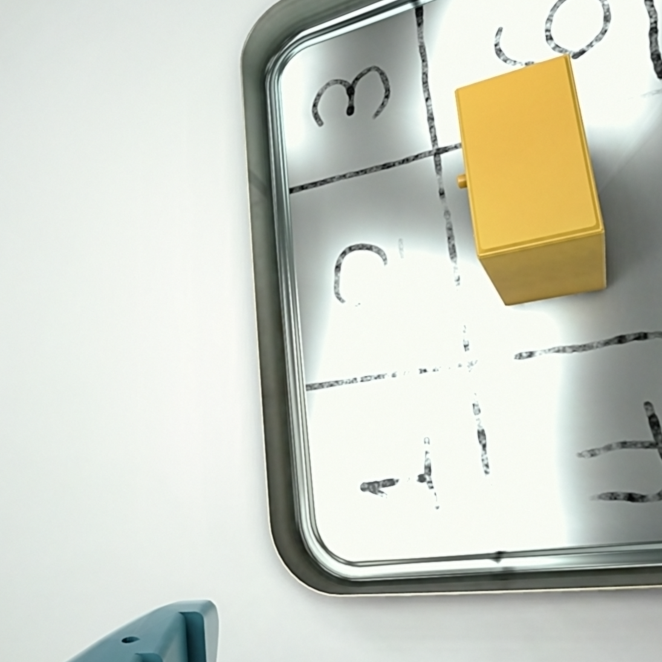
* **camera proximity the spot at (525,301) vs the yellow block at (522,129):** yellow block at (522,129)
* **the spot at (385,610) camera depth (centimeters):** 16
* **depth order the spot at (402,499) vs the spot at (72,626) - farther:** spot at (72,626)
* **shallower of the spot at (589,574) and the spot at (661,38):** spot at (589,574)
* **the spot at (428,654) depth value (centimeters):** 16
